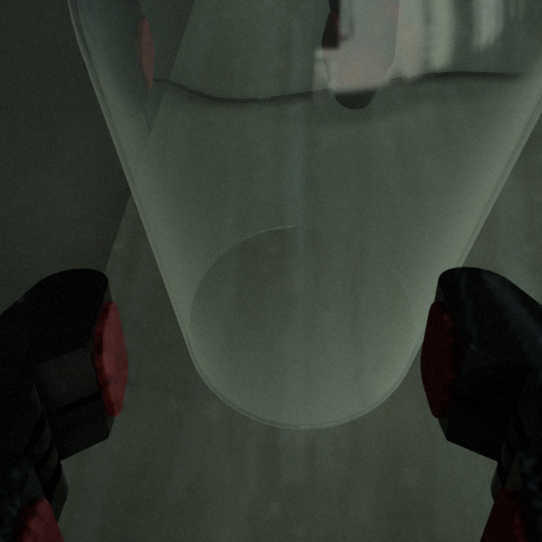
Input: Checking: how far is the surface at (380, 448) from my camera right now, in cm? Leave out the unit.
Output: 27.4
Input: Checking: how far is the surface at (467, 534) from my camera right now, in cm? Leave out the unit.
Output: 25.0
Input: Checking: how far is the surface at (471, 517) from my camera right now, in cm? Leave out the unit.
Output: 25.4
Input: Checking: how far is the surface at (68, 163) from my camera right now, in cm? Leave out the unit.
Output: 147.8
